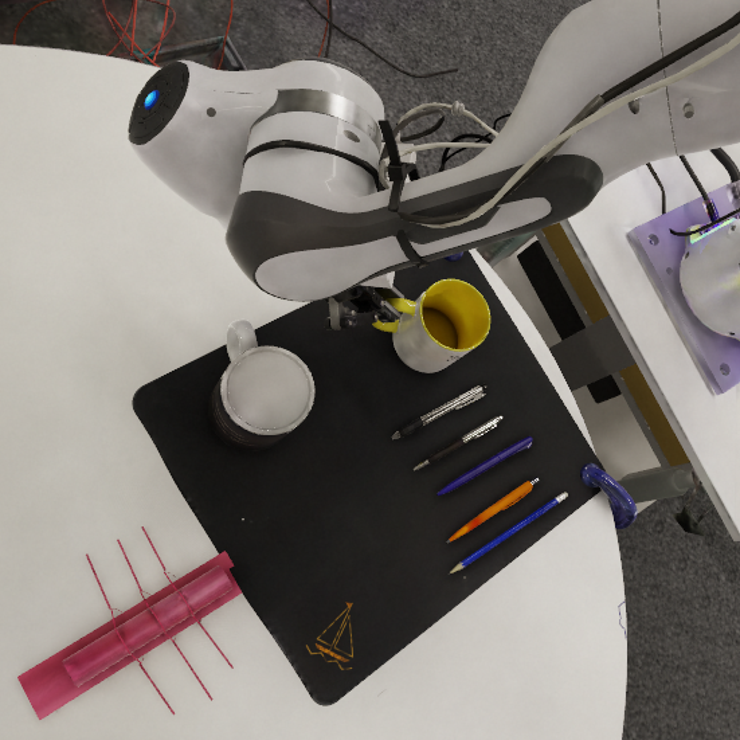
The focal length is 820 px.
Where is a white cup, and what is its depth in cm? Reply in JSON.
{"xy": [430, 339], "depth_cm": 86.5}
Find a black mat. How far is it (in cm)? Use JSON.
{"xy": [314, 527], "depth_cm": 86.0}
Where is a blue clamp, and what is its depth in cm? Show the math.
Location: (621, 509)
Edges: (588, 463), (631, 523)
Apparent size = sqrt((631 - 588)^2 + (523 - 463)^2) = 74 px
Physical size: about 9.2 cm
Depth = focal length * physical size / apparent size = 820 * 9.2 / 74 = 101.9 cm
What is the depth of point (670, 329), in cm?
110.6
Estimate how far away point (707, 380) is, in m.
1.110
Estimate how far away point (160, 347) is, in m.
0.845
